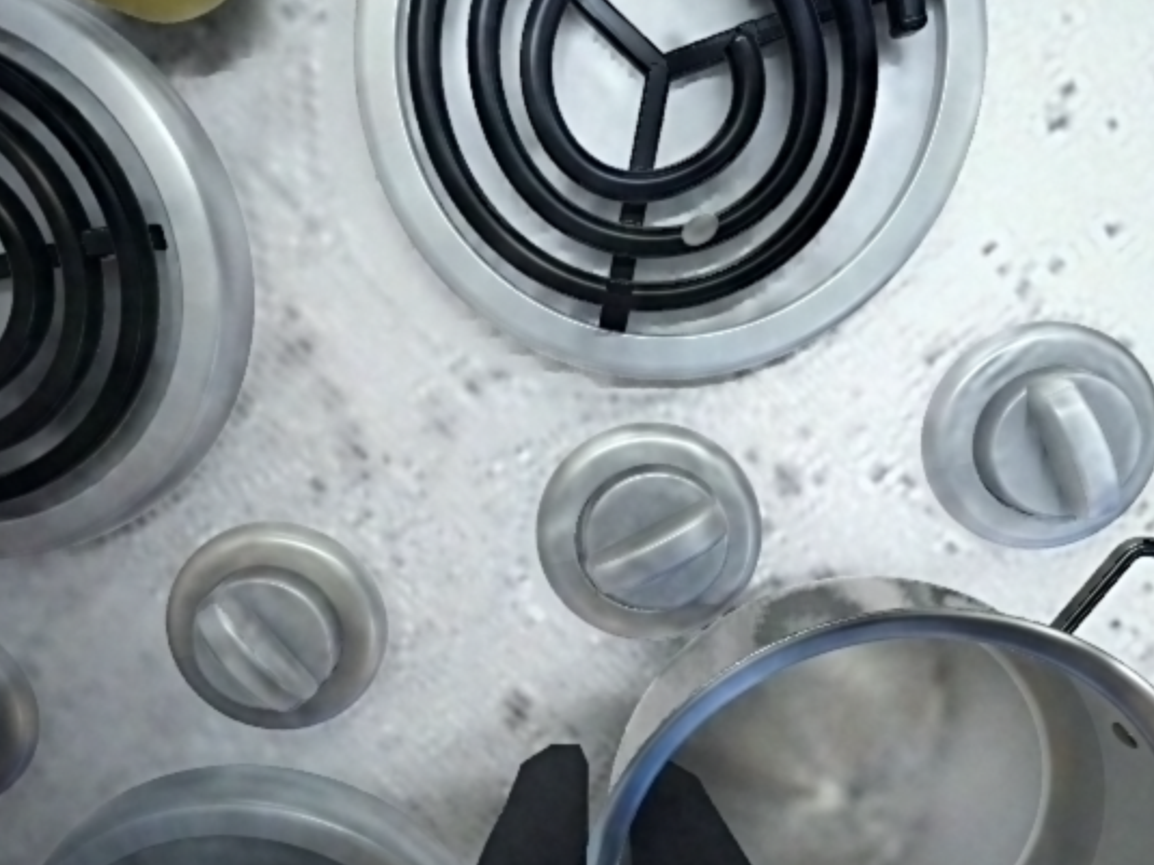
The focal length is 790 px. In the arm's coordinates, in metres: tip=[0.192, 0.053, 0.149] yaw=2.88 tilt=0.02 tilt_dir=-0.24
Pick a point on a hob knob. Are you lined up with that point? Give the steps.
Hob knob: at (1068, 445)
Where the gripper would land: (605, 647)
Offset right in the picture ≈ 0.098 m
Offset up in the picture ≈ 0.057 m
Picture right, in the arm's axes = (cos(yaw), sin(yaw)) = (cos(2.88), sin(2.88)) = (-0.966, 0.259)
Picture up, in the arm's axes = (-sin(yaw), cos(yaw)) = (-0.259, -0.966)
Move = offset right × picture right + offset up × picture up = 0.098 × (-0.966, 0.259) + 0.057 × (-0.259, -0.966) = (-0.109, -0.030) m
Target = tip + move = (0.192, 0.053) + (-0.109, -0.030) = (0.083, 0.023) m
Length of the move = √((-0.109)² + (-0.030)²) = 0.113 m
Lined up (within 0.02 m)? 0.113 ≥ 0.02, so no
